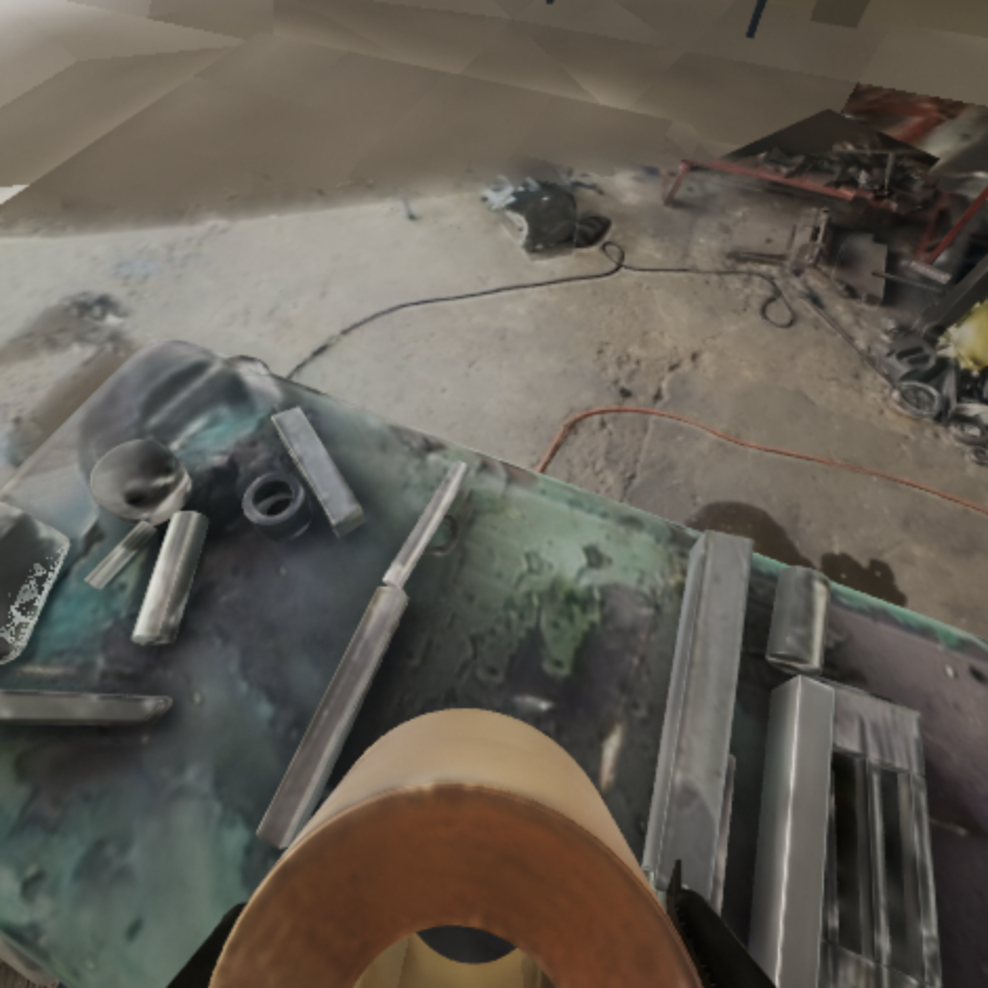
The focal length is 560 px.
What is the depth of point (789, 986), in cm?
11.6
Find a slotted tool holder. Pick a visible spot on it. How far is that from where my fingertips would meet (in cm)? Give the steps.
Where the fingertips would meet: at (465, 929), depth: about 7.9 cm
Slotted tool holder: at (896, 923), depth: about 13.0 cm
Forward = object depth - fingertip depth = 13.0 - 7.9 = 5.1 cm
Right of the fingertips: about 9.8 cm
Down from the fingertips: about 4.4 cm
Straight-line distance = sqrt(forward^2 + right^2 + down^2) = sqrt(5.1^2 + 9.8^2 + 4.4^2) = 11.9 cm
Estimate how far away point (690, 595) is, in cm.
16.8
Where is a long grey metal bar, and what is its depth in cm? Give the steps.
Position in the image: (696, 764)
Edge pixels: (664, 716), (731, 725)
Size in pixels = sqrt((731 - 664)^2 + (725 - 716)^2) = 68 px
Physical size: about 1.7 cm
Distance = focal length * physical size / size in pixels = 560 * 1.7 / 68 = 14.0 cm
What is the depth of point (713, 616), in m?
0.16
